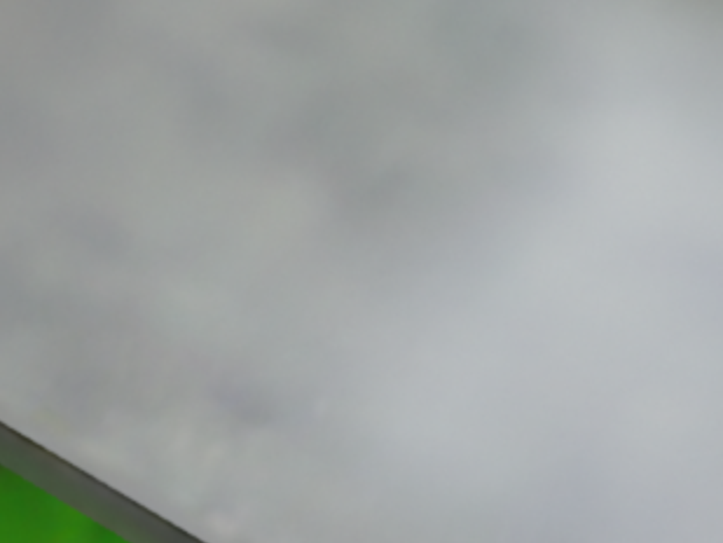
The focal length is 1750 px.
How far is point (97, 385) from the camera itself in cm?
31.2

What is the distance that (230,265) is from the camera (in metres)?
0.326

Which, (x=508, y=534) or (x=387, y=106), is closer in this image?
(x=508, y=534)

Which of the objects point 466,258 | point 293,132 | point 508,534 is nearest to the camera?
point 508,534

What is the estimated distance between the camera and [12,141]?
348 millimetres

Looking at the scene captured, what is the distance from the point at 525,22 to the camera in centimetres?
35.7

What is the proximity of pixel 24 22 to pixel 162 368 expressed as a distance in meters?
0.095

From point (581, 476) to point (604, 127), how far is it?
7.7 centimetres

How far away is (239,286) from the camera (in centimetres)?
32.3

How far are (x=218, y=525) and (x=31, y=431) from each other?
3.9 centimetres

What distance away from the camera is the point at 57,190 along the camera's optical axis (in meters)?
0.339

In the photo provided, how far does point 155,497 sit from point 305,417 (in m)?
0.029

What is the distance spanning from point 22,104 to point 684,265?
13.6cm

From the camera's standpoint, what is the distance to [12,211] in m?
0.337

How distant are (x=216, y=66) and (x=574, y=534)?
0.414 feet

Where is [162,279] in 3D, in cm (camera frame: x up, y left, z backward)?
(-0.1, 3.7, -32.5)

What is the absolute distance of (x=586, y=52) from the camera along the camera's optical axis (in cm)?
35.1

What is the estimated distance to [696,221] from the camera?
1.063ft

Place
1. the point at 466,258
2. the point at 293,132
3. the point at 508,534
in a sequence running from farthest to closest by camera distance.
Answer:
1. the point at 293,132
2. the point at 466,258
3. the point at 508,534

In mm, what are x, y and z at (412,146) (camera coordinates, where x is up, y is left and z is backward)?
(24, -10, -340)

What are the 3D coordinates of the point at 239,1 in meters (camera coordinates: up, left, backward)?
(0.057, 0.025, -0.366)

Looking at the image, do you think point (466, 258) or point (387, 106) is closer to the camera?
point (466, 258)

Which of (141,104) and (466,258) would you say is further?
(141,104)
